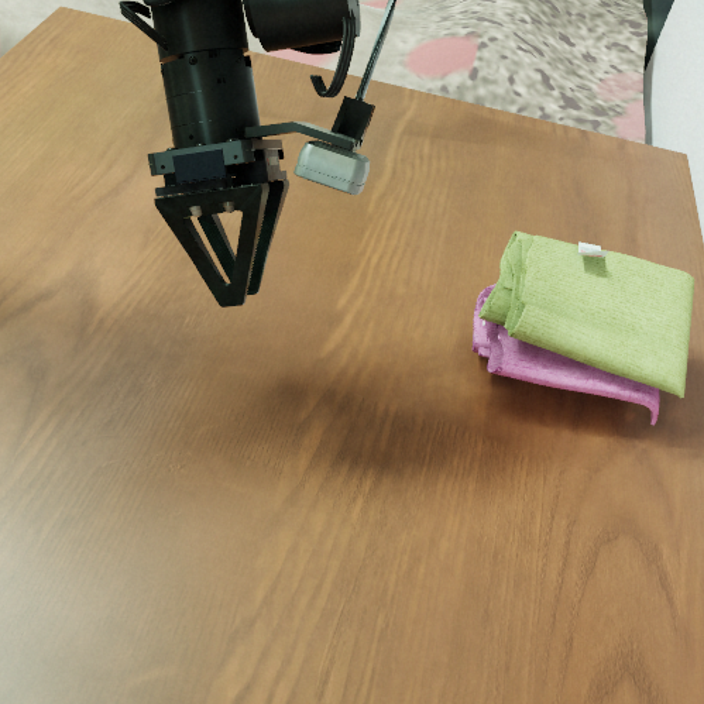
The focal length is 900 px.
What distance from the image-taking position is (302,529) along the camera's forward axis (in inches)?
23.85

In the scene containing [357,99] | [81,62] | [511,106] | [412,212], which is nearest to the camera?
[357,99]

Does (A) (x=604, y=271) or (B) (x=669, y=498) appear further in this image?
(A) (x=604, y=271)

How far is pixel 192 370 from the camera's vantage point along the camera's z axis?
696 mm

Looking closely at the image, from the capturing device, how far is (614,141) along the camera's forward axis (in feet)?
3.571

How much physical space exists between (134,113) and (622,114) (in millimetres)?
691

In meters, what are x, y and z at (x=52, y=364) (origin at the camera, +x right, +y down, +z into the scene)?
(-0.228, 0.010, 0.675)

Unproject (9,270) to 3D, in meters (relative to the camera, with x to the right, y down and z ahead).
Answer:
(-0.289, -0.069, 0.744)

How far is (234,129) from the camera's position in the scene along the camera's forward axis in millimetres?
547

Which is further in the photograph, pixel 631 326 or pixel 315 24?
pixel 631 326

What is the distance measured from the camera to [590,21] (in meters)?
1.380

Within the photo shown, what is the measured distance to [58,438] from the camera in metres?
0.626

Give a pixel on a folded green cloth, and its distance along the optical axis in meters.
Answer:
(624, 312), 0.711 meters

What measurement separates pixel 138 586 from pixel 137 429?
129 mm

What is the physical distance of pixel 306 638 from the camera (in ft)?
1.801

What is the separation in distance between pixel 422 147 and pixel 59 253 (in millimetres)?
432

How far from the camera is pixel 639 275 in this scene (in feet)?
2.420

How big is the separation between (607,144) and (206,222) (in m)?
0.641
